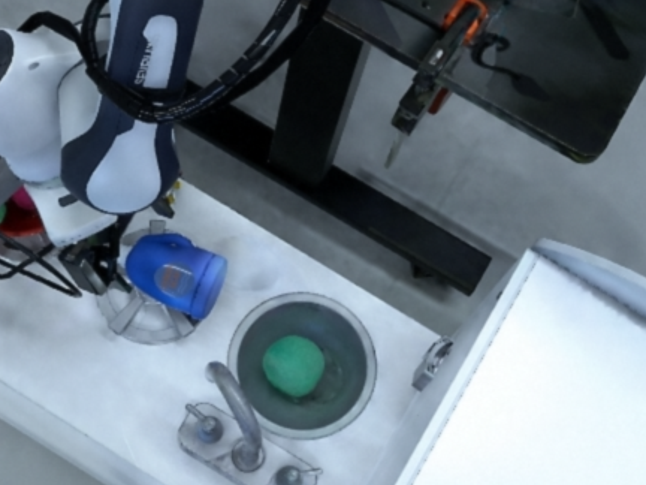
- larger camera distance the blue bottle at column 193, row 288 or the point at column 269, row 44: the blue bottle at column 193, row 288
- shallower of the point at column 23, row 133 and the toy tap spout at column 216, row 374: the point at column 23, row 133
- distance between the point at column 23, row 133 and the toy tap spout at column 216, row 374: 33 cm
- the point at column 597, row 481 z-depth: 116 cm
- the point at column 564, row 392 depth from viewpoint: 118 cm
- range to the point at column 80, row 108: 115 cm
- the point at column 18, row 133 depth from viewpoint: 120 cm
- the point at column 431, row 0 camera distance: 135 cm
